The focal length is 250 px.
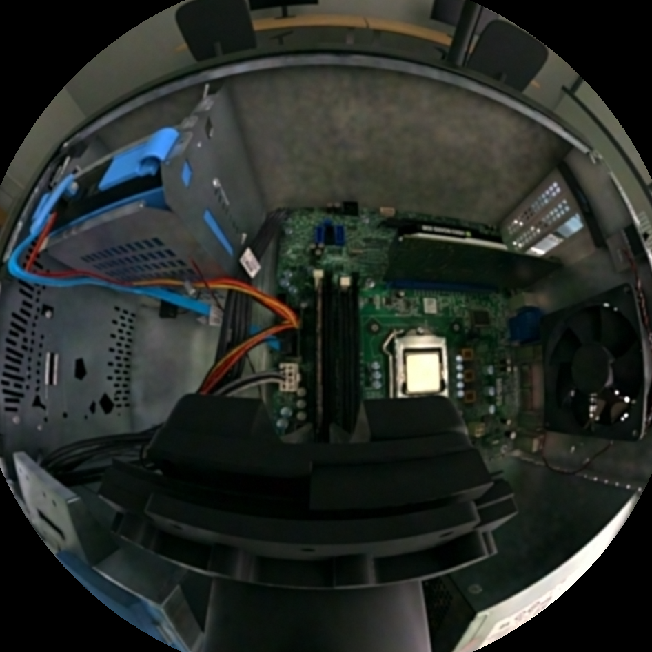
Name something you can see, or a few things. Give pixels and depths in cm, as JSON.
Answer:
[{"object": "cpu chip", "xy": [424, 383], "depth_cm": 17.8}, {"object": "installed ram module", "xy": [318, 371], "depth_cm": 15.1}]

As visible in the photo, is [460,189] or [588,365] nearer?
[588,365]

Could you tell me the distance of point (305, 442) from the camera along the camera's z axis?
0.349 feet

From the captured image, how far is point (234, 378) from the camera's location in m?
0.146

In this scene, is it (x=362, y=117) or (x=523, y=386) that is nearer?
(x=362, y=117)

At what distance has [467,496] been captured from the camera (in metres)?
0.028

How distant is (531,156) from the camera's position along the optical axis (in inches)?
4.61

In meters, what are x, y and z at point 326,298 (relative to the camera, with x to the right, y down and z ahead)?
(0.000, -0.022, 0.194)

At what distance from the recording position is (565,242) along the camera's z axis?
5.07 inches

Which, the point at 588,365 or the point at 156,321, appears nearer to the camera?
the point at 588,365

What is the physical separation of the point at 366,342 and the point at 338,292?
0.047 m

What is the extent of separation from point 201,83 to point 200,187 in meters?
0.083

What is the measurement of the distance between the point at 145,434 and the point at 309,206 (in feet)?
0.756

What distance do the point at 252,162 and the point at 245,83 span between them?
2.84 inches

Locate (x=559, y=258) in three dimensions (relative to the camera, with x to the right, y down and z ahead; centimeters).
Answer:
(19.9, -5.8, 13.7)

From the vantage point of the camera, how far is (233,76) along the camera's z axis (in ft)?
0.274

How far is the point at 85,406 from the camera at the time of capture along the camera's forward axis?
0.398 ft

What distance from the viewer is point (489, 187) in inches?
6.60
